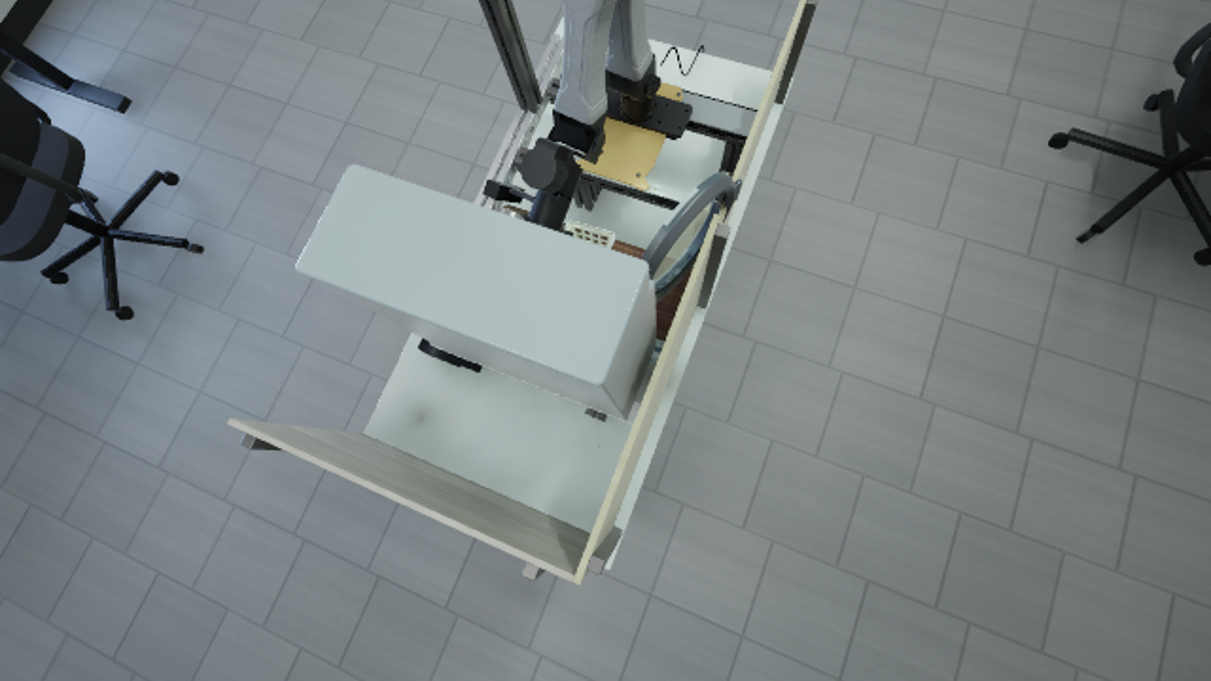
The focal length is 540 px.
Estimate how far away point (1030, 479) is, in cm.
170.4
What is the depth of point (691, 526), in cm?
176.8
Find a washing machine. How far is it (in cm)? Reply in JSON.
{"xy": [534, 335], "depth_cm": 55.9}
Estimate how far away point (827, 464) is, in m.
1.77
